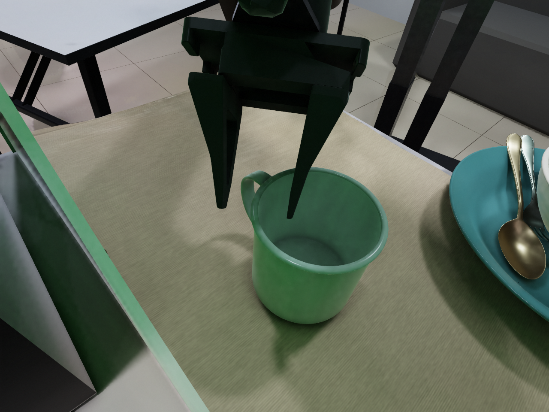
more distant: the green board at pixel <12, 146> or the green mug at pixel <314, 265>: the green board
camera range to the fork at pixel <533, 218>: 0.33m
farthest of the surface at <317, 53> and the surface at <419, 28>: the surface at <419, 28>
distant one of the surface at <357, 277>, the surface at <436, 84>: the surface at <436, 84>
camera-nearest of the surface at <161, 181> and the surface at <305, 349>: the surface at <305, 349>
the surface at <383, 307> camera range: 0.26m
